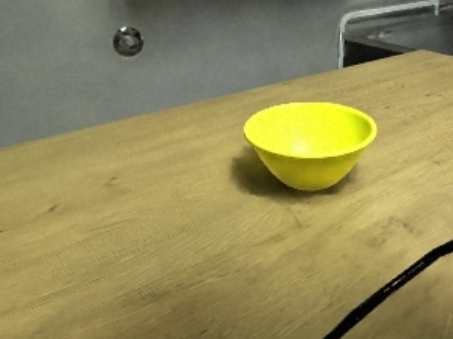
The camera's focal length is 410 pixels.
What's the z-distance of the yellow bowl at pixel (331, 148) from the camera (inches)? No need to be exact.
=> 23 inches.
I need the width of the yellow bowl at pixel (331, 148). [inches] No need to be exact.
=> 5 inches.
